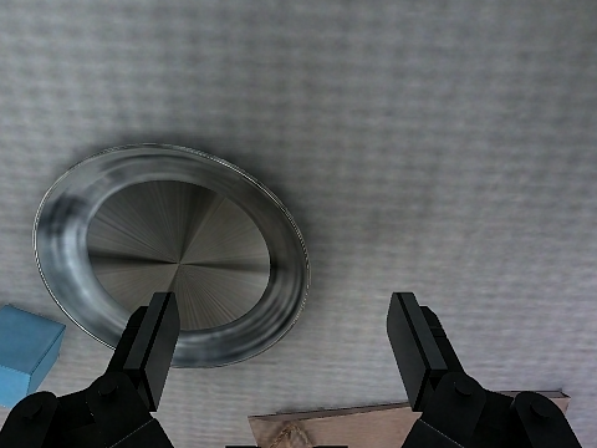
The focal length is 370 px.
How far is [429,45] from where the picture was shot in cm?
14.6

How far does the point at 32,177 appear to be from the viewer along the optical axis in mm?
170

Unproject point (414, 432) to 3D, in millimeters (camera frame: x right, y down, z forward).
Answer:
(28, 51, 93)

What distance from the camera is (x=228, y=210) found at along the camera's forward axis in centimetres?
17.9

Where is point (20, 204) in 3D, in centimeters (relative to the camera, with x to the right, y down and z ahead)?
(-13.7, -0.9, 17.7)

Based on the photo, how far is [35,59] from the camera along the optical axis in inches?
5.68

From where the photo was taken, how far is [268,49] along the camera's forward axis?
0.476 feet

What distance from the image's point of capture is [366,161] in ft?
0.554

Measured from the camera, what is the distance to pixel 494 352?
9.10 inches

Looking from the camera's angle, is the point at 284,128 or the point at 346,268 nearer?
the point at 284,128

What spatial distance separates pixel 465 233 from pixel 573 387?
14.7 cm

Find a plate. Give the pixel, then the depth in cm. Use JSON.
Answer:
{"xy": [139, 243], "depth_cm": 18.8}

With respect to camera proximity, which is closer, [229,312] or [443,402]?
[443,402]

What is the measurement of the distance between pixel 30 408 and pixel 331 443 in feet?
0.721

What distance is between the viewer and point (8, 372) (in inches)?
7.24

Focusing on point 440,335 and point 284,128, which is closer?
point 440,335

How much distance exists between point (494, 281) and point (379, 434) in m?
0.139

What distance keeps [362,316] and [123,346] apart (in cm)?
13.3
